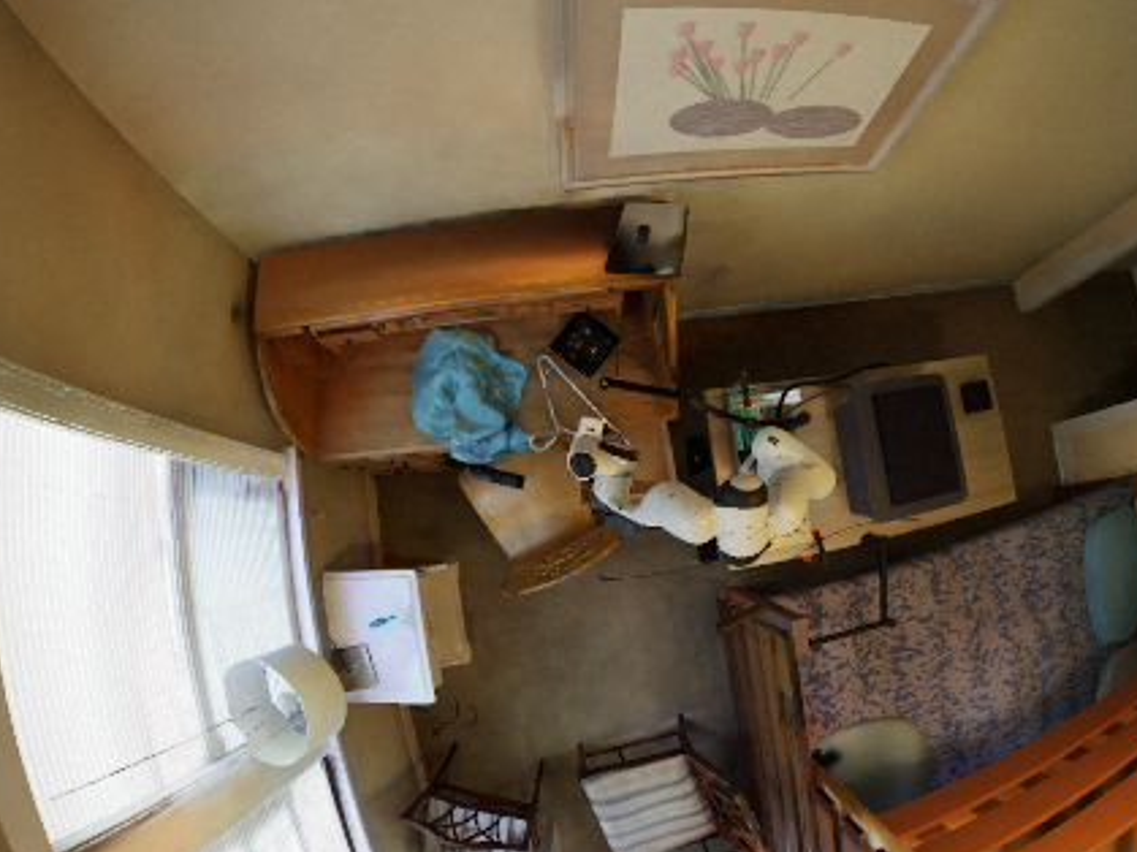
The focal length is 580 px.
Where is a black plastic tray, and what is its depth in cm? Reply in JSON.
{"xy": [565, 335], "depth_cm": 191.3}
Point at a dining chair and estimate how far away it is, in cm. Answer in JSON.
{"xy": [503, 831], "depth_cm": 164.1}
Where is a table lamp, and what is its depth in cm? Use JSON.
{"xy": [272, 739], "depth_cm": 107.6}
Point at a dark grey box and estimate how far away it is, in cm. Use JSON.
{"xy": [899, 424], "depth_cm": 170.8}
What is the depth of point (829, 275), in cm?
258.0
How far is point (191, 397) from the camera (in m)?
1.160
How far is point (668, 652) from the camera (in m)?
2.357
